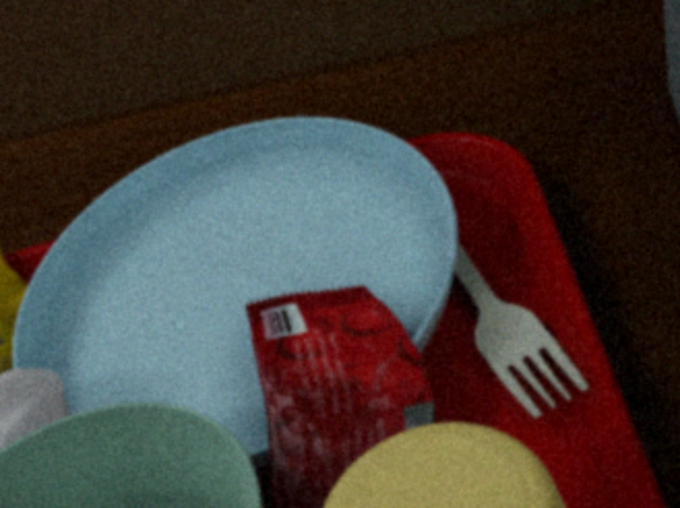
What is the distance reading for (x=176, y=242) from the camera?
1.592ft

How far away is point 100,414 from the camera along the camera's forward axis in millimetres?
362

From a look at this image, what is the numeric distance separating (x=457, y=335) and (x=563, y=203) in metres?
0.087

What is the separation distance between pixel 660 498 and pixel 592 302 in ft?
0.356

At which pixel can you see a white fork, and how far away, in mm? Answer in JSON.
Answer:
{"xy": [497, 323], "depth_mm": 403}

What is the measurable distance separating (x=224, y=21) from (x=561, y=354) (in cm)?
31.2

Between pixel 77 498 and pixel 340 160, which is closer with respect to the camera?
pixel 77 498

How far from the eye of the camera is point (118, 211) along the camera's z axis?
49.5 centimetres

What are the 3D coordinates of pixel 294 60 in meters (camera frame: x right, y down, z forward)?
(-0.026, -0.110, 0.614)

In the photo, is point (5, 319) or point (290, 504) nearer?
point (290, 504)

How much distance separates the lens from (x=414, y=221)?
450mm

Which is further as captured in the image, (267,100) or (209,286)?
(267,100)

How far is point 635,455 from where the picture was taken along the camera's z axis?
0.327 meters

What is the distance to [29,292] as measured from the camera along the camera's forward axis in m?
0.458

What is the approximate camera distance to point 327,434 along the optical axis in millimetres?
356

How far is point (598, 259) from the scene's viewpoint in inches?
16.77

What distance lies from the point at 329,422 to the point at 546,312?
0.097 meters

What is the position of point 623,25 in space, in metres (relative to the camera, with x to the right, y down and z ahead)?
(0.146, -0.118, 0.554)
